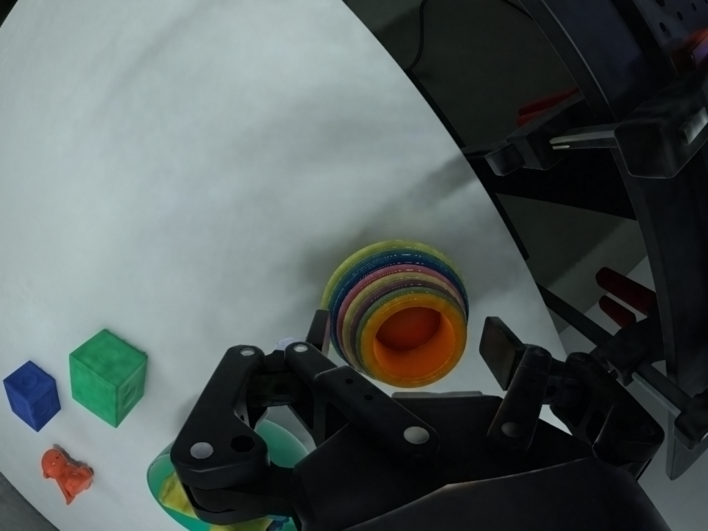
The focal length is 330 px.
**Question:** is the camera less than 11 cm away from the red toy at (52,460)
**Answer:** no

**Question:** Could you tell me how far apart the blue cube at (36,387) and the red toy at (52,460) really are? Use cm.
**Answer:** 15.6 cm

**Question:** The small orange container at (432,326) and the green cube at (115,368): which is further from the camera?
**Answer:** the green cube

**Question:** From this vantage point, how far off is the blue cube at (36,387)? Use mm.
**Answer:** 235 mm

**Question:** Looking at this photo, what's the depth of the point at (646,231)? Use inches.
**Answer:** 4.6 in

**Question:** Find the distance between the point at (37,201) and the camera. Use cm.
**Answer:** 21.0 cm

